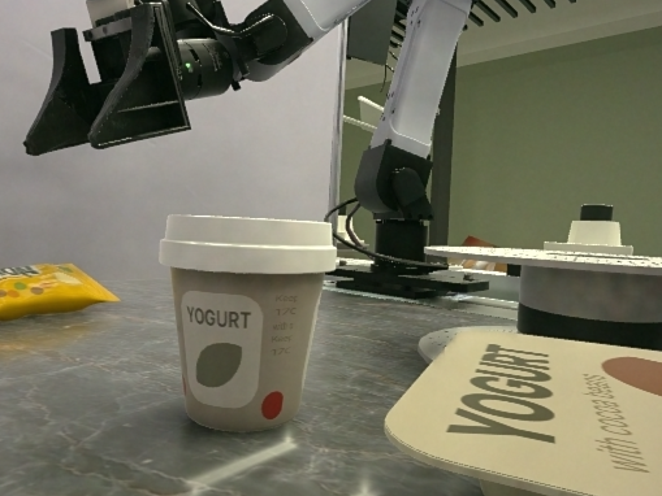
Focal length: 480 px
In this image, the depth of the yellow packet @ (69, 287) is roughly 36.7 cm.
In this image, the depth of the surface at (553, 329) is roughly 27.3 cm.
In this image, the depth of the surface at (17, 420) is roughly 17.1 cm.
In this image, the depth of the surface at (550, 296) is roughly 27.5 cm.
